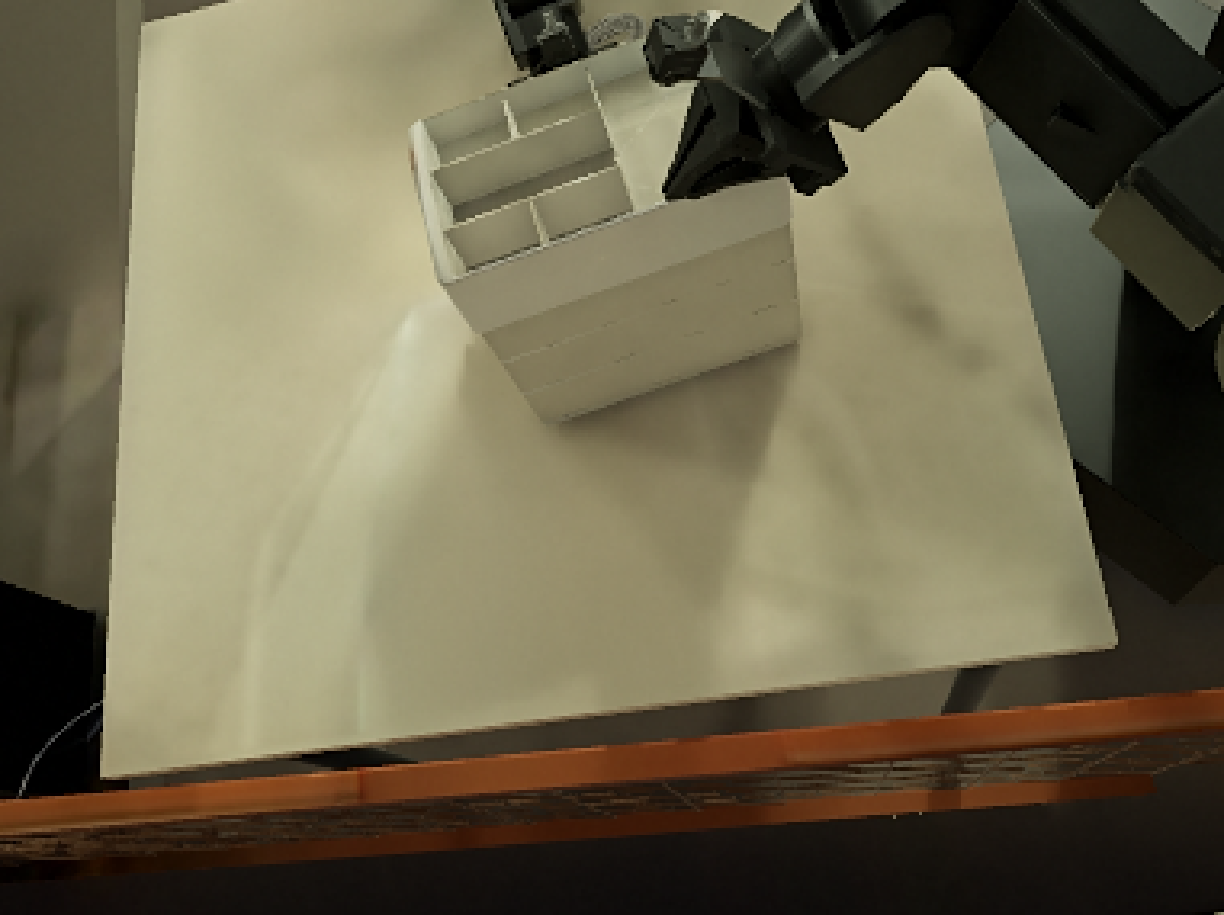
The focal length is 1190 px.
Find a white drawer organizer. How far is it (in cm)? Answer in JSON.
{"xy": [621, 309], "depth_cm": 86.4}
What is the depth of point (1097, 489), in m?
1.398
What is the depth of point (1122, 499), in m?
1.365
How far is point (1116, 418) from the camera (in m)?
1.390
